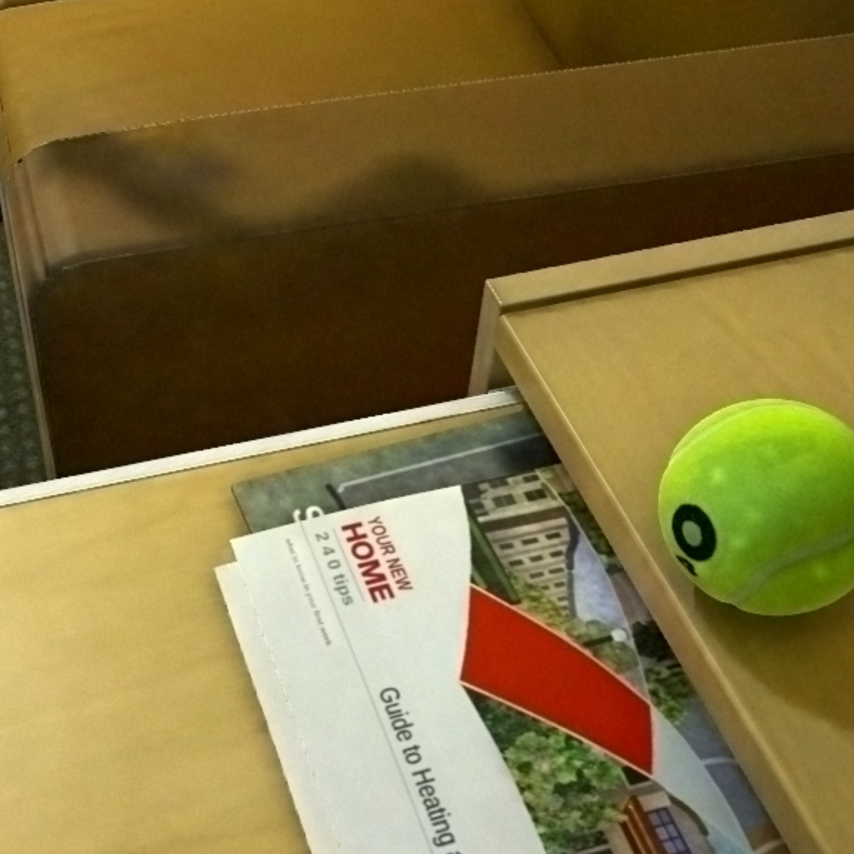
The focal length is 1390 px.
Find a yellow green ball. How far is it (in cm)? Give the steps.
Location: (762, 538)
Opposite edges: (773, 398), (773, 614)
Apparent size = 614 − 398 = 216 px
Actual size ≈ 6.5 cm
Depth = focal length × actual size / apparent size = 1390 × 6.5 / 216 = 41.8 cm
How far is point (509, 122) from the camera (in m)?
0.701
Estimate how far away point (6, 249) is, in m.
1.733
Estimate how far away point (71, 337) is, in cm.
66.1
